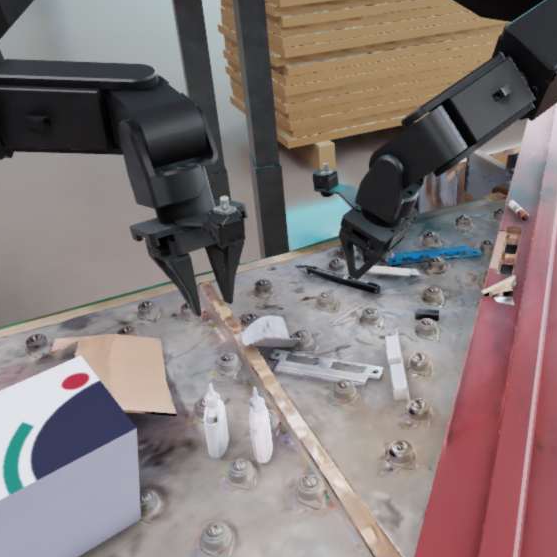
the silver strike plate at pixel column 286, row 366 depth:
0.851 m
the white printed carton at pixel column 7, row 488 z distance from camera:
0.527 m
viewer distance to the point at column 466, row 92:
0.801 m
